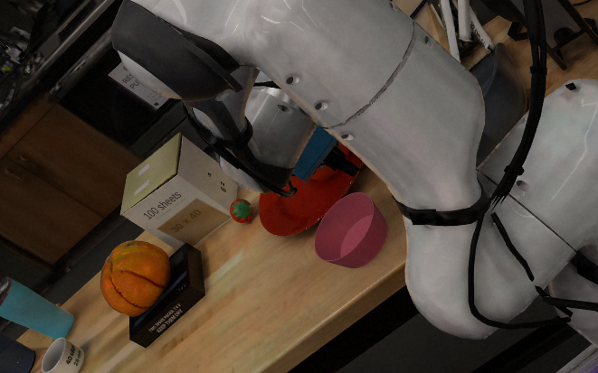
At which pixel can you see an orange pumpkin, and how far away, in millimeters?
[128, 273], 1530 millimeters

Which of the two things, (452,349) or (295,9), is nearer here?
(295,9)

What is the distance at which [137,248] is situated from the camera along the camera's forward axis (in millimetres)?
1560

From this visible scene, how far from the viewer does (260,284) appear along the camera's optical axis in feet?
4.703

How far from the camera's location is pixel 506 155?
0.707m

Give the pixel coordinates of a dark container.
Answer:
(13, 359)

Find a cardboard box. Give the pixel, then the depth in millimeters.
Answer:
(182,219), 1620 millimeters

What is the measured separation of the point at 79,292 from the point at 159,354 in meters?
0.486

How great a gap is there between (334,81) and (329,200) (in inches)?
30.61

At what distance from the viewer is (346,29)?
60.3 cm

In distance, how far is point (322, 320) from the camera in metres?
1.261

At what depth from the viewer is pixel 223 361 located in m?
1.389

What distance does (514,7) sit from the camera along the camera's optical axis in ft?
3.648

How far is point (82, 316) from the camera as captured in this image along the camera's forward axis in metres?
1.875

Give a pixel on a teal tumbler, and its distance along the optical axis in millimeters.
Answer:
(58,320), 1859 millimeters

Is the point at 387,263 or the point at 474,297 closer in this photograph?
the point at 474,297

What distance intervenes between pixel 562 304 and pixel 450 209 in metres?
0.132

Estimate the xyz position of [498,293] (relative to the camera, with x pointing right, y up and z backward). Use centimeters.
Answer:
(16.3, -8.8, -69.4)

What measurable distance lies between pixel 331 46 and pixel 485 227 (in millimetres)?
195

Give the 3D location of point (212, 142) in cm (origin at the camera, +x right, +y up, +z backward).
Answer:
(-9.8, 5.0, -95.3)

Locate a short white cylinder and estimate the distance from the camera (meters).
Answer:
[60, 357], 1.795 meters

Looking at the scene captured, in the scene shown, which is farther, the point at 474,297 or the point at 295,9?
the point at 474,297
